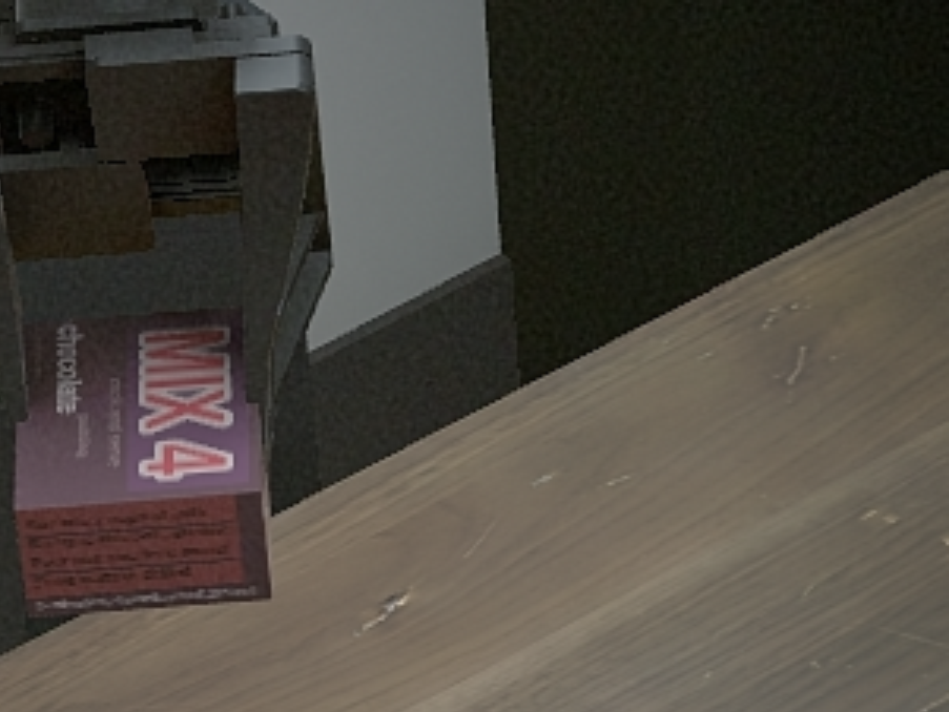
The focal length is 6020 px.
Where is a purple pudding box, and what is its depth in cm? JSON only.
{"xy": [118, 505], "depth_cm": 161.4}
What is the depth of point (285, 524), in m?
1.982
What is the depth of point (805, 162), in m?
3.214
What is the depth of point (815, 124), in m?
3.203
